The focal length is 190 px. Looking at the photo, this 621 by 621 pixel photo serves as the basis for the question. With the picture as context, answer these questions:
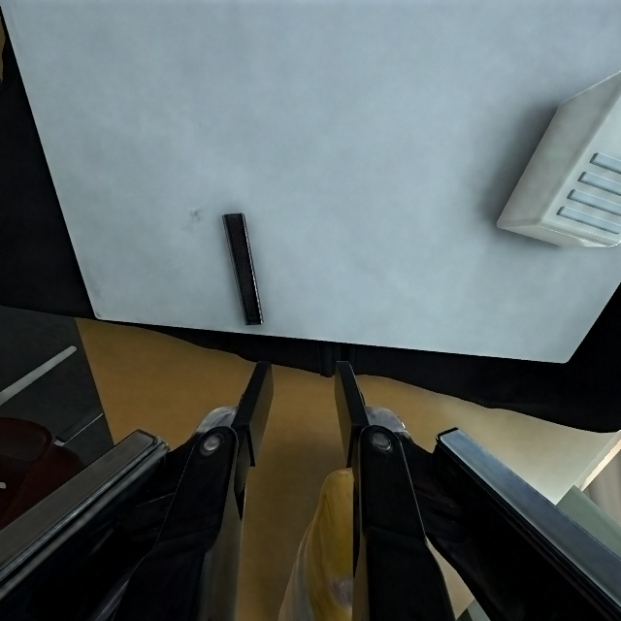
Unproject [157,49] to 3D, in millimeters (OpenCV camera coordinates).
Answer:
(-60, -103, 74)

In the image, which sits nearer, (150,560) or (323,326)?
(150,560)

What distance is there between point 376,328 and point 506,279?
0.075 meters

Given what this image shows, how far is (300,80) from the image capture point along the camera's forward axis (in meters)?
0.077

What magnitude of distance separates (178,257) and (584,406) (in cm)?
27.4

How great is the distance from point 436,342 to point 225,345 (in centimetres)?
14.1

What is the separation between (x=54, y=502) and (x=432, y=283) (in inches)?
5.83

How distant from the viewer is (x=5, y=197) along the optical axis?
9.2 cm

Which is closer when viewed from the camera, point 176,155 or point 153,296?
point 176,155

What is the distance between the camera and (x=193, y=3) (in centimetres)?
7.0

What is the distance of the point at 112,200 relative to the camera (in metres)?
0.091

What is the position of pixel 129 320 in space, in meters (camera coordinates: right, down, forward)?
(-0.108, 0.006, 0.113)

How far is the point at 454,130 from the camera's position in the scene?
0.271 ft

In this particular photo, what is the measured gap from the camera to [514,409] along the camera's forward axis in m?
0.149

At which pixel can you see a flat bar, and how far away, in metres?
(251, 313), 0.107 metres

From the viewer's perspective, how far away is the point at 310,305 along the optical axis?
110mm

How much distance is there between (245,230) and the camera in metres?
0.093

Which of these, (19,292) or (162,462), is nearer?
(162,462)
